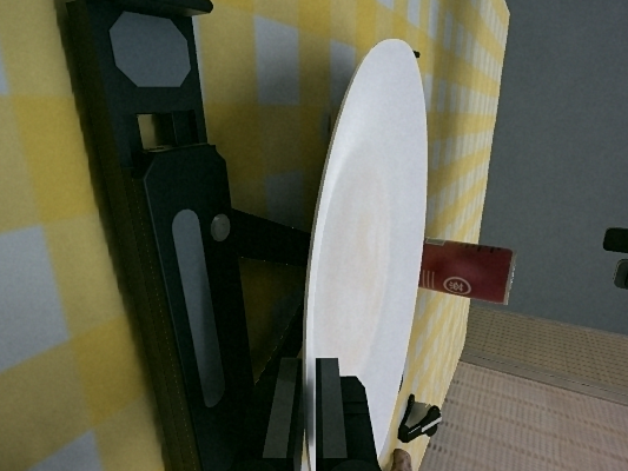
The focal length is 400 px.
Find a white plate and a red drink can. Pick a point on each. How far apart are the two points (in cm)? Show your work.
White plate: at (383, 88), depth ≈ 16.4 cm
Red drink can: at (478, 272), depth ≈ 34.3 cm
Difference in the image plane ≈ 13.9 cm
Depth difference = 34.3 - 16.4 = 17.9 cm
Straight-line distance = sqrt(difference in the image plane^2 + depth difference^2) = sqrt(13.9^2 + 17.9^2) = 22.7 cm
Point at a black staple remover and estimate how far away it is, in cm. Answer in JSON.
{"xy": [414, 424], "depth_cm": 44.2}
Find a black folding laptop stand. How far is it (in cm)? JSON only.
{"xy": [119, 17], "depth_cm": 8.5}
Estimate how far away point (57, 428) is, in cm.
9.7
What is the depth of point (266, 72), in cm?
14.6
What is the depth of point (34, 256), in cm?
8.6
